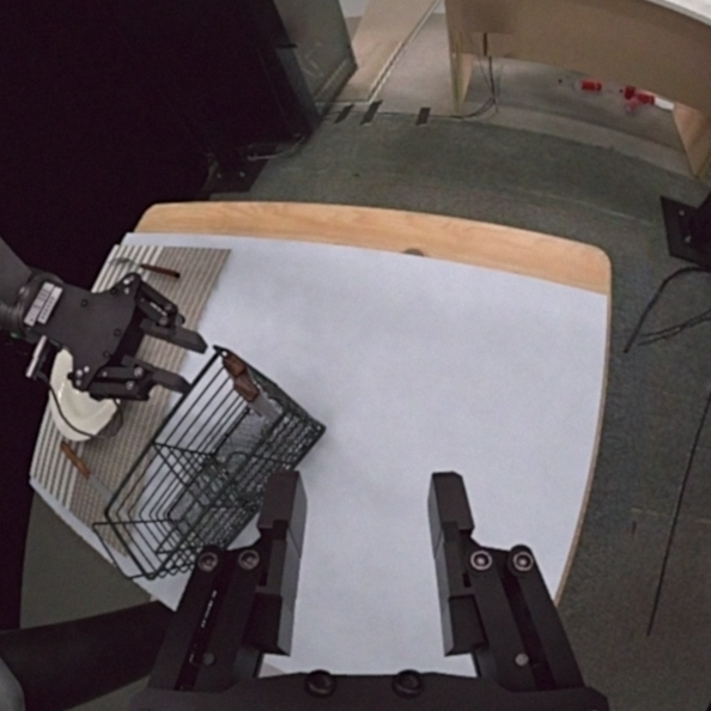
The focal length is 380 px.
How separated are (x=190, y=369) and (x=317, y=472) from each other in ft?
0.715

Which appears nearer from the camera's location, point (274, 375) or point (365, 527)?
point (365, 527)

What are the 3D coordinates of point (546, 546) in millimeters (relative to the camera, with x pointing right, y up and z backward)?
(183, -184, -297)

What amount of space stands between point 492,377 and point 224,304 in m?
0.346

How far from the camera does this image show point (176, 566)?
0.967ft

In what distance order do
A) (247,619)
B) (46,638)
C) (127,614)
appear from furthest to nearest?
1. (127,614)
2. (46,638)
3. (247,619)

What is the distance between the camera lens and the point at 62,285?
0.218 metres

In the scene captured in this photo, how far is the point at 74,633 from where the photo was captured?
31.5 cm

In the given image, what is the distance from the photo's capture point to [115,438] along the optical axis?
44.8 cm

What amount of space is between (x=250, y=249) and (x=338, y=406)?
0.262 metres

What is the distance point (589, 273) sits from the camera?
395mm

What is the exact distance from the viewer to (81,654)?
29.2 centimetres

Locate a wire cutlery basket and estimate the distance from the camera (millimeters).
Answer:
[291, 408], 286 millimeters

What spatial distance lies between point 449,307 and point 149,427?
1.334 feet

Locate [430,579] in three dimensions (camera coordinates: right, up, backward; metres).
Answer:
(0.071, -0.217, -0.313)

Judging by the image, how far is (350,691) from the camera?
1.85 inches

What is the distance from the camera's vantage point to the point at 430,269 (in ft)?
1.388

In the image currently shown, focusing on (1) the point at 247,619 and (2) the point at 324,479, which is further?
(2) the point at 324,479
